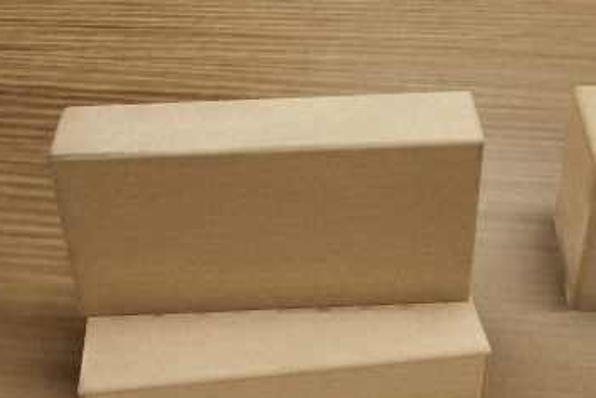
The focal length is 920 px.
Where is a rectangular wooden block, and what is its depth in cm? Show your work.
Pixel: (154, 247)
Endpoints: (58, 212), (479, 195)
Apparent size = √((479 - 58)² + (212 - 195)²) = 421 px
Physical size ≈ 6.0 cm
Distance from the camera = focal length × physical size / apparent size = 920 × 6.0 / 421 = 13.1 cm
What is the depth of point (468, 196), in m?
0.13
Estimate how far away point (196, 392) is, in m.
0.13
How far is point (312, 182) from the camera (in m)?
0.13
